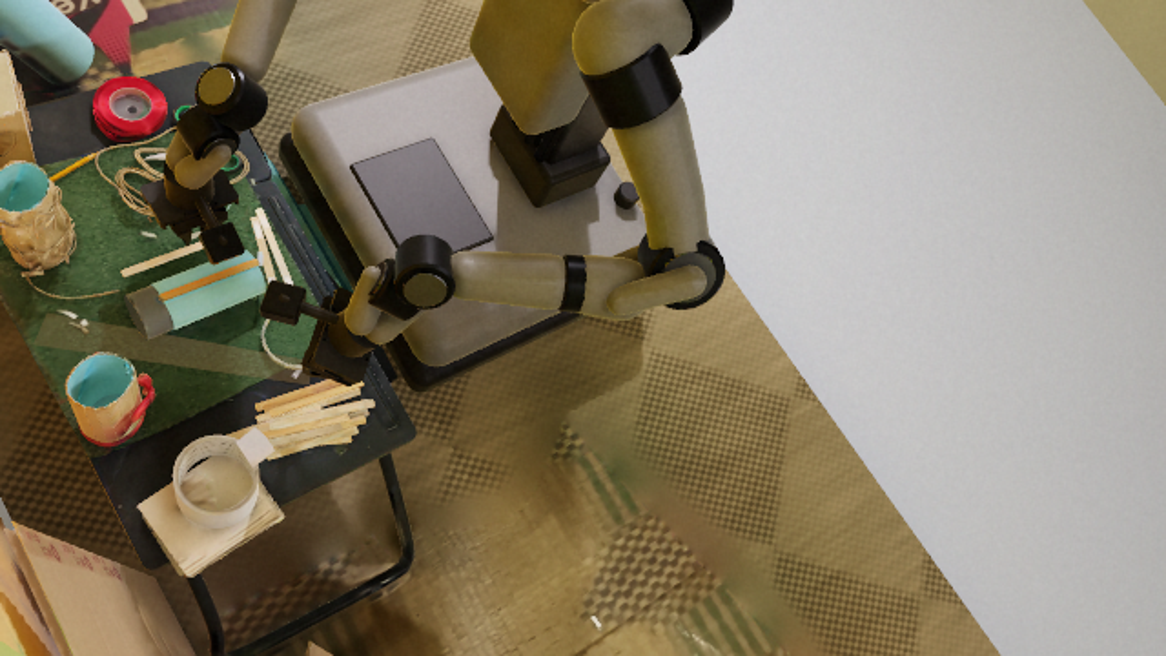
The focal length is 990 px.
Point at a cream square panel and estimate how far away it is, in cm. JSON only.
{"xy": [168, 525], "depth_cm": 118.1}
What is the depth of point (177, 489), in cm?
114.4
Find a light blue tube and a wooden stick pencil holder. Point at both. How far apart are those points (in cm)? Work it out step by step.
Light blue tube: at (219, 281), depth ~ 128.4 cm
Wooden stick pencil holder: at (112, 379), depth ~ 120.3 cm
Difference in the image plane ~ 15.9 cm
Depth difference = 128.4 - 120.3 = 8.1 cm
Total distance = sqrt(difference in the image plane**2 + depth difference**2) = sqrt(15.9**2 + 8.1**2) = 17.8 cm
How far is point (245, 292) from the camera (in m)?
1.31
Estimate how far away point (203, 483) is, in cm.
121.4
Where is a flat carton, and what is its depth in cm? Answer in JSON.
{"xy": [115, 605], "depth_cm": 108.1}
